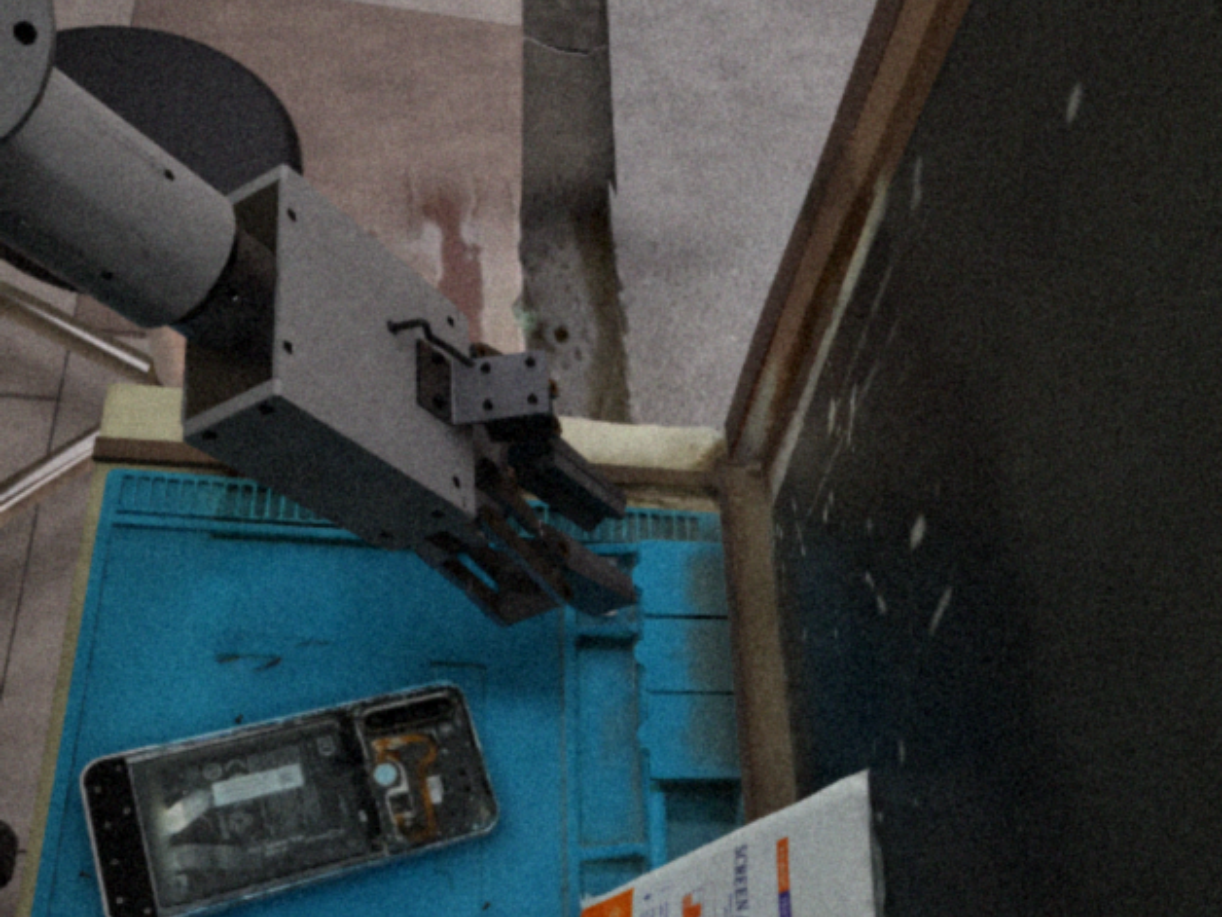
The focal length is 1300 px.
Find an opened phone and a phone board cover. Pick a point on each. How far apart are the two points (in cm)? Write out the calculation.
Opened phone: pixel (150, 805), depth ~ 52.8 cm
Phone board cover: pixel (456, 783), depth ~ 56.0 cm
Gap across the image ~ 11.7 cm
Depth gap = 56.0 - 52.8 = 3.2 cm
Total distance = sqrt(gap across the image**2 + depth gap**2) = sqrt(11.7**2 + 3.2**2) = 12.1 cm
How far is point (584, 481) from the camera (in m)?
0.56
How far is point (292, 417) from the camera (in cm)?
39.4
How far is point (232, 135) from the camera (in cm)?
122.1
